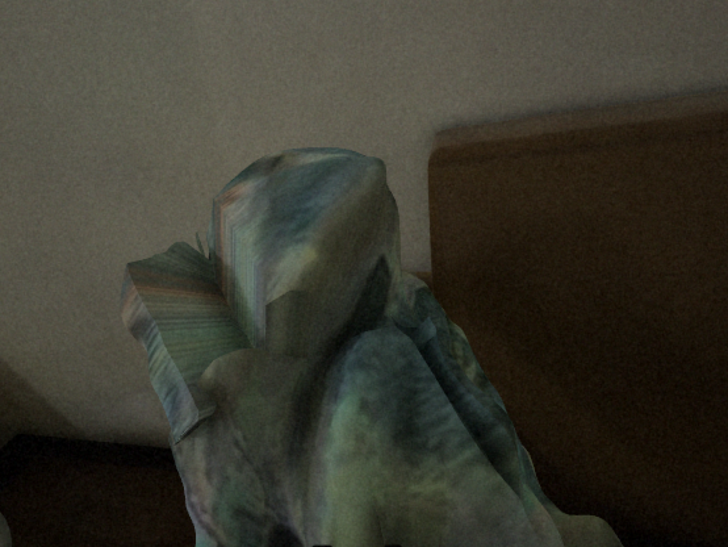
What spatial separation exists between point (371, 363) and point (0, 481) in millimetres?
1638

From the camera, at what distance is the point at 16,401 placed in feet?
3.322

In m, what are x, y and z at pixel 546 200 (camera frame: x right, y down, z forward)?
(0.149, -0.059, 0.282)

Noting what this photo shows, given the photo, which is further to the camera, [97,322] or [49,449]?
[49,449]

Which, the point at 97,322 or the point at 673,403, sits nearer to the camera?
the point at 673,403

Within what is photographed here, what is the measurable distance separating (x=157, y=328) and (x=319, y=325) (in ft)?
0.131

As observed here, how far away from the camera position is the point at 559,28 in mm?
340

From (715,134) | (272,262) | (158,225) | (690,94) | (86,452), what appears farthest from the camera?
(86,452)

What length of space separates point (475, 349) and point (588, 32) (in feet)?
1.059

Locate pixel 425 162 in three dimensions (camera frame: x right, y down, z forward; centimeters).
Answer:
(7.6, -13.6, 43.1)

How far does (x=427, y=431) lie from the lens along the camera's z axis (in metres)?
0.093

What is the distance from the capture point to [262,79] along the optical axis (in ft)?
1.378

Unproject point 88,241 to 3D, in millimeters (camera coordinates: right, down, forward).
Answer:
(-478, -54, 615)

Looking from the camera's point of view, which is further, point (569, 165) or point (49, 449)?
point (49, 449)

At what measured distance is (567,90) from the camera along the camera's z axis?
364mm

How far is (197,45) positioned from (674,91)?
0.513 m

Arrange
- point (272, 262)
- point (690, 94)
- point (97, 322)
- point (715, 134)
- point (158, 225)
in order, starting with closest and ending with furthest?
point (272, 262)
point (715, 134)
point (690, 94)
point (158, 225)
point (97, 322)

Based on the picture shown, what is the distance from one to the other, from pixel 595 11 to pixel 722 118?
0.507ft

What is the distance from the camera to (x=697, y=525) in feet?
1.086

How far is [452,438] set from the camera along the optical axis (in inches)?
3.60

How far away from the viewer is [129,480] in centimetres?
103.5

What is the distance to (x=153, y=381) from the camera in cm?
8.2
